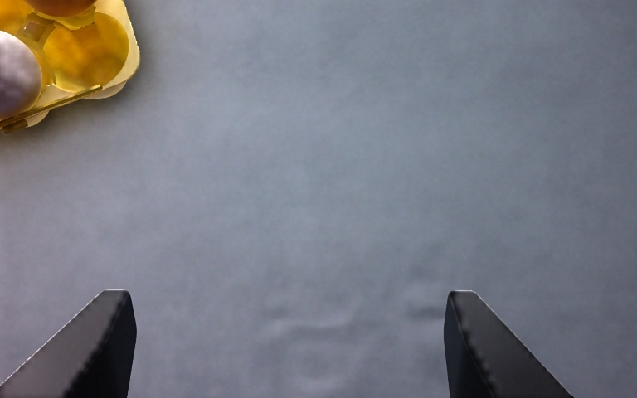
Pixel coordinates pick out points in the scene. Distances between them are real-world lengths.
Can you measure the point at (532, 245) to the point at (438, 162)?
5.8 cm

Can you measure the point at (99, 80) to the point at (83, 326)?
29.8 cm

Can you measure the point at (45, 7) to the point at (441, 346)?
24.8 cm

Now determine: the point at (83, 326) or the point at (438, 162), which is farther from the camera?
the point at (438, 162)

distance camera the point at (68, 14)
36.9 cm

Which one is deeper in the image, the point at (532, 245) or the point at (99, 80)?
the point at (99, 80)

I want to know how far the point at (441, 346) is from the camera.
32.3 cm

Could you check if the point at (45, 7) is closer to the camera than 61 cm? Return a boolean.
true

